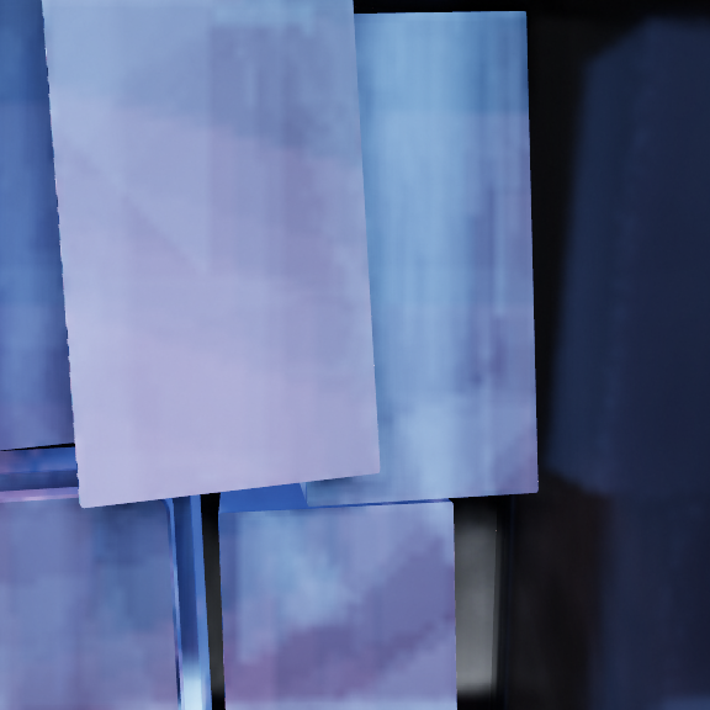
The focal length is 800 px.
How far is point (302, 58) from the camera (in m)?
0.082
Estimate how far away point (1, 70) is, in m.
0.099
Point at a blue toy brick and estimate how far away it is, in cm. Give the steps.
Position in the image: (228, 125)
Edge pixels: (60, 254), (365, 231)
Apparent size = √((365 − 60)² + (254 − 231)²) = 306 px
True size ≈ 3.1 cm
Distance = focal length × true size ÷ apparent size = 800 × 3.1 ÷ 306 = 8.1 cm
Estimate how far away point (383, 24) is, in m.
0.102
